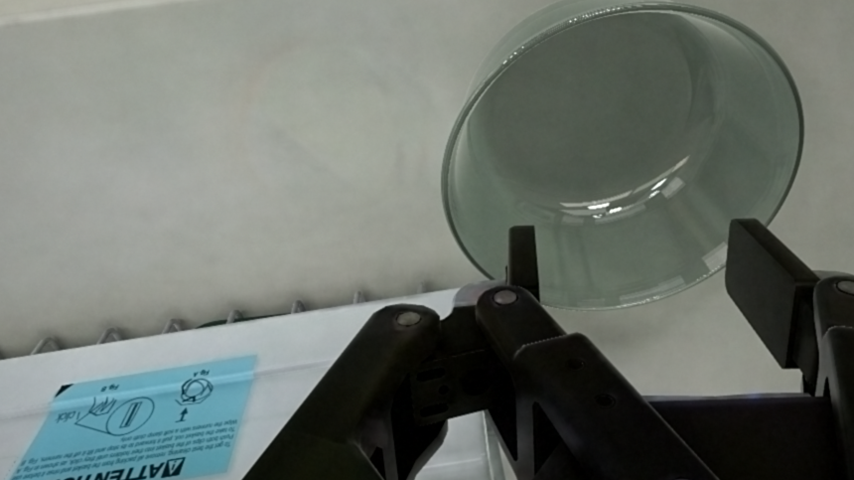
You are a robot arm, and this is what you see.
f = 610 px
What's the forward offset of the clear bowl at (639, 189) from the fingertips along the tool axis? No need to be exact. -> approximately 15 centimetres
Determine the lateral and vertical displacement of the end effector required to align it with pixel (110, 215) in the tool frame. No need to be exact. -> left by 23 centimetres and down by 5 centimetres
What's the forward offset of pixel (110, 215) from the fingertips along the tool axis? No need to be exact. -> approximately 13 centimetres
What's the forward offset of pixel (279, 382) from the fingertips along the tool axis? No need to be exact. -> approximately 8 centimetres
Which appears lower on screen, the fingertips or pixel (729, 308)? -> pixel (729, 308)
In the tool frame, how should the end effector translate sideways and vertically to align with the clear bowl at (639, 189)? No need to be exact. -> right by 4 centimetres and down by 4 centimetres
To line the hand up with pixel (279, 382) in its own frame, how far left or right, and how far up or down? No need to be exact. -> left by 14 centimetres and down by 11 centimetres
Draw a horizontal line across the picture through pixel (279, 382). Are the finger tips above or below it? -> above
